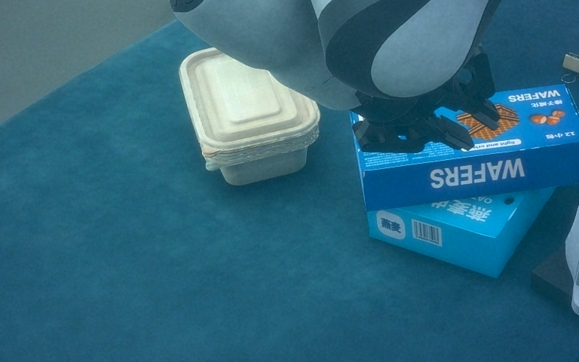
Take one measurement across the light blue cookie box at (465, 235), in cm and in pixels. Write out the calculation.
Physical span ≈ 6.6 cm
Endpoints: (461, 199), (470, 269)
Span in the image = √((470 - 461)² + (269 - 199)²) = 71 px
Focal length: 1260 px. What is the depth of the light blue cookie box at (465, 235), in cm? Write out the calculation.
Distance = focal length · physical span / span in the image = 1260 · 6.6 / 71 = 117.1 cm
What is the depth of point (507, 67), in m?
1.391
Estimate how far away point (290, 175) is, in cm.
129.8
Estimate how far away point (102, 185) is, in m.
1.322
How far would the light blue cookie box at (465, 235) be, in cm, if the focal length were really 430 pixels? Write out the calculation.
Distance = focal length · physical span / span in the image = 430 · 6.6 / 71 = 40.0 cm
